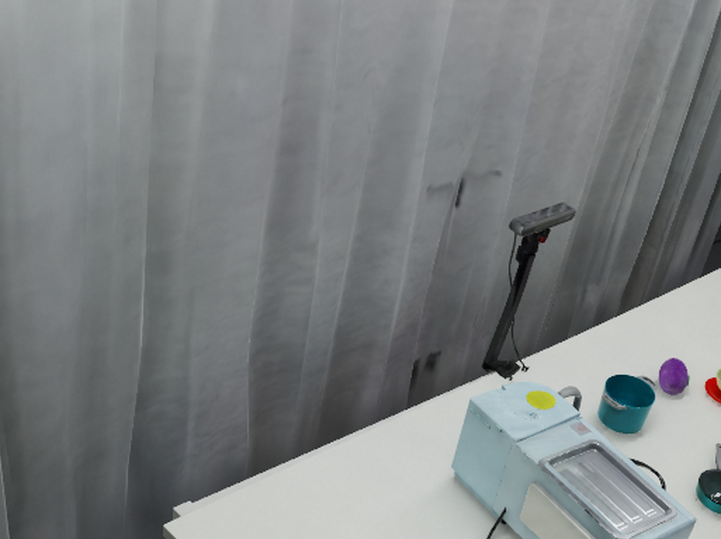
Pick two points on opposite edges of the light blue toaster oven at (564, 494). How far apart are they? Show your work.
True size ≈ 24.4 cm
Opposite edges: (522, 537), (613, 445)
Apparent size = √((613 - 522)² + (537 - 445)²) = 129 px
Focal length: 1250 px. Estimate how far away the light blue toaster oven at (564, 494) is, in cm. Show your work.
Depth = focal length × true size / apparent size = 1250 × 24.4 / 129 = 236.4 cm
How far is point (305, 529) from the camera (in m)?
2.304
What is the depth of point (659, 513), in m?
2.252
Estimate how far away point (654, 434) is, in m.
2.748
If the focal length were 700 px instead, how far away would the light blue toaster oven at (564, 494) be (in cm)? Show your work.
Depth = focal length × true size / apparent size = 700 × 24.4 / 129 = 132.4 cm
